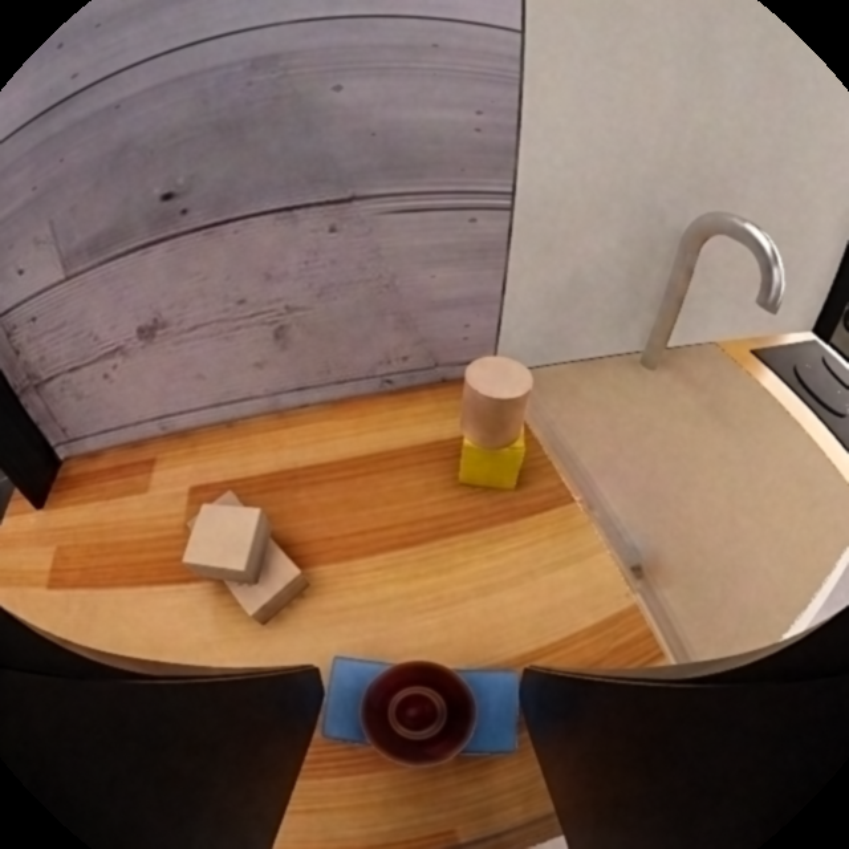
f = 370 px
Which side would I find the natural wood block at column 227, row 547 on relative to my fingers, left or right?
For the natural wood block at column 227, row 547, it's left.
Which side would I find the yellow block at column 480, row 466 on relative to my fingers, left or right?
For the yellow block at column 480, row 466, it's right.
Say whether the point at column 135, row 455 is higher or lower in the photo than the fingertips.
In the photo, the point at column 135, row 455 appears higher than the fingertips.
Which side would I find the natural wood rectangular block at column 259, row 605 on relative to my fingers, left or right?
For the natural wood rectangular block at column 259, row 605, it's left.
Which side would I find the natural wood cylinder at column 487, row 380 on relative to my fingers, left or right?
For the natural wood cylinder at column 487, row 380, it's right.
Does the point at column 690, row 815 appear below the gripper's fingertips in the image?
Yes.
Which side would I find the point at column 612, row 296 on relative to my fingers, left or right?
For the point at column 612, row 296, it's right.
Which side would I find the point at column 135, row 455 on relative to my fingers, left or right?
For the point at column 135, row 455, it's left.
